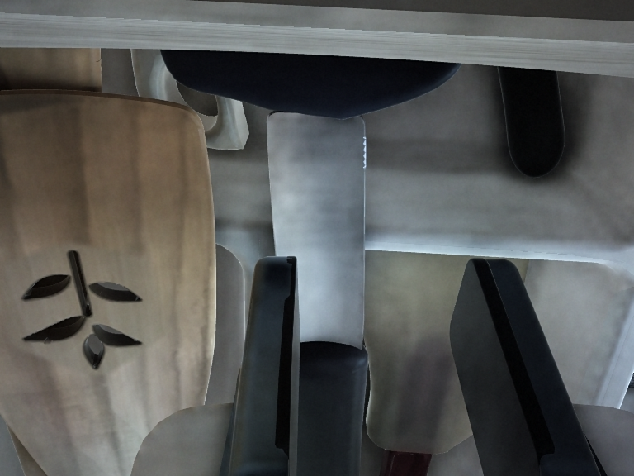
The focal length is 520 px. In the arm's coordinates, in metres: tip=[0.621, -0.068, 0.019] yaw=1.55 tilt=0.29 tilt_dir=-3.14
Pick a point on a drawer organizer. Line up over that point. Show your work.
Drawer organizer: at (624, 302)
Going straight down, the gripper lands at: (366, 222)
Offset right in the picture: about 0.063 m
Offset up in the picture: about -0.019 m
Picture right, in the arm's axes = (cos(yaw), sin(yaw)) = (cos(1.55), sin(1.55)) = (0.021, 1.000)
Picture up, in the arm's axes = (-sin(yaw), cos(yaw)) = (-1.000, 0.021)
Move = offset right * picture right + offset up * picture up = 0.063 * (0.021, 1.000) + (-0.019) * (-1.000, 0.021) = (0.020, 0.063) m
Goal = tip + move = (0.621, -0.068) + (0.020, 0.063) = (0.641, -0.005) m
Length of the move = sqrt(0.020^2 + 0.063^2) = 0.066 m
Lined up before moving (within 0.02 m)? 0.066 >= 0.02, so no
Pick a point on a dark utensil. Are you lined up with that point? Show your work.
Dark utensil: at (533, 109)
Going straight down, the gripper lands at: (366, 222)
Offset right in the picture: about 0.046 m
Offset up in the picture: about 0.022 m
Picture right, in the arm's axes = (cos(yaw), sin(yaw)) = (cos(1.55), sin(1.55)) = (0.021, 1.000)
Picture up, in the arm's axes = (-sin(yaw), cos(yaw)) = (-1.000, 0.021)
Move = offset right * picture right + offset up * picture up = 0.046 * (0.021, 1.000) + 0.022 * (-1.000, 0.021) = (-0.021, 0.046) m
Goal = tip + move = (0.621, -0.068) + (-0.021, 0.046) = (0.600, -0.022) m
Length of the move = sqrt((-0.021)^2 + 0.046^2) = 0.051 m
Lined up (within 0.02 m)? 0.051 >= 0.02, so no
